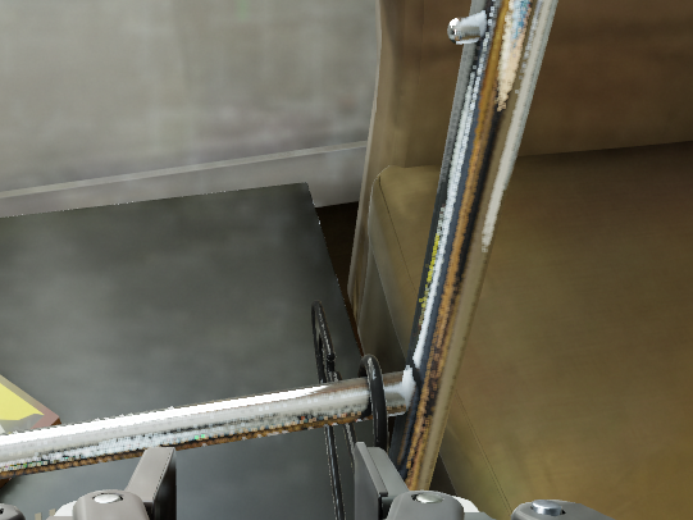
**need distance the black hanger @ (377, 393) to pixel (351, 483)
Give it in cm.**
roughly 46.1 centimetres

**From this vantage point, how far off is the black hanger @ (377, 393)? Give it in cm.**
roughly 40.2 centimetres

**Depth estimate for pixel (351, 483), please. Give it in cm.**
roughly 83.6 centimetres

**Q: distance between pixel (338, 114) and pixel (245, 146)? Give it in cm.**
roughly 18.4 centimetres

**Compute the depth of pixel (555, 141) in camera coordinates. Give it in cm.**
roughly 118.1 centimetres

**Distance between pixel (555, 141) and pixel (173, 311) please
Give it in cm.**
roughly 57.1 centimetres

**From this vantage point, how far off is pixel (245, 146)? Give it in cm.**
roughly 157.3 centimetres

